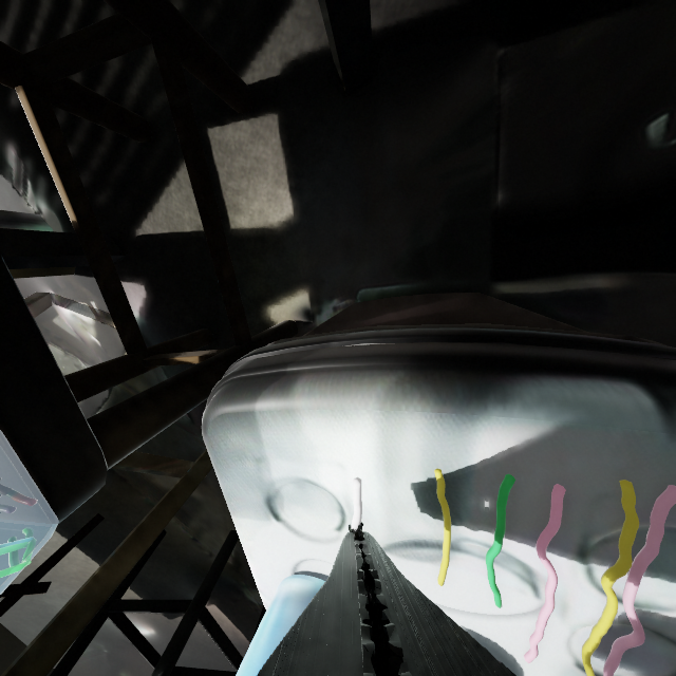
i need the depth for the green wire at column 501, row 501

Estimated at 9.9 cm.

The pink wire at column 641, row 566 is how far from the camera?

I'd say 9.3 cm.

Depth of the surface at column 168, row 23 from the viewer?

23.5 cm from the camera.

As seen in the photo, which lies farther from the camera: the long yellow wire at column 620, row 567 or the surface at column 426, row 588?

The surface at column 426, row 588, I'd say.

